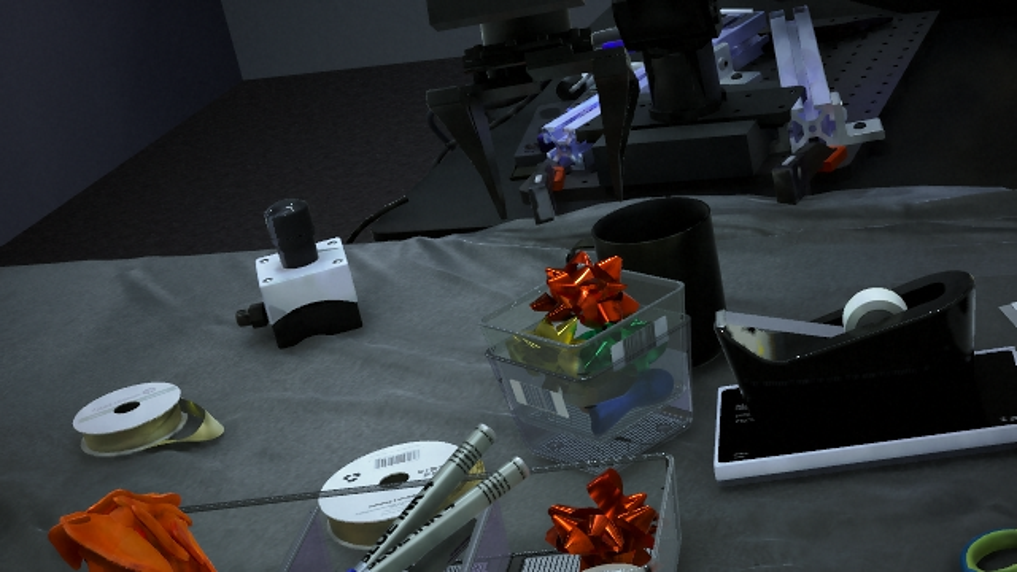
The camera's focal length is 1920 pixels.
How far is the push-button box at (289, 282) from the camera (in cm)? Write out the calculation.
True size ≈ 10.7 cm
Edge pixels: (269, 208), (305, 338)
Apparent size = √((305 − 269)² + (338 − 208)²) = 135 px
Depth = focal length × true size / apparent size = 1920 × 10.7 / 135 = 152.2 cm
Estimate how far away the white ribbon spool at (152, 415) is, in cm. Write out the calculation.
True size ≈ 9.4 cm
Edge pixels: (76, 429), (203, 406)
Apparent size = √((203 − 76)² + (429 − 406)²) = 129 px
Depth = focal length × true size / apparent size = 1920 × 9.4 / 129 = 139.9 cm
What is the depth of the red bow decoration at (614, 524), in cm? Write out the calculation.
True size ≈ 5.0 cm
Edge pixels: (570, 554), (643, 505)
Apparent size = √((643 − 570)² + (554 − 505)²) = 88 px
Depth = focal length × true size / apparent size = 1920 × 5.0 / 88 = 109.1 cm
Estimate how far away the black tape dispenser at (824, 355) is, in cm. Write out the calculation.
True size ≈ 14.7 cm
Edge pixels: (732, 371), (973, 330)
Apparent size = √((973 − 732)² + (371 − 330)²) = 244 px
Depth = focal length × true size / apparent size = 1920 × 14.7 / 244 = 115.7 cm
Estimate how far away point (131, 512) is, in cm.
109.2
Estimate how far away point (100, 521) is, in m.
1.080
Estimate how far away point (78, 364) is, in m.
1.598
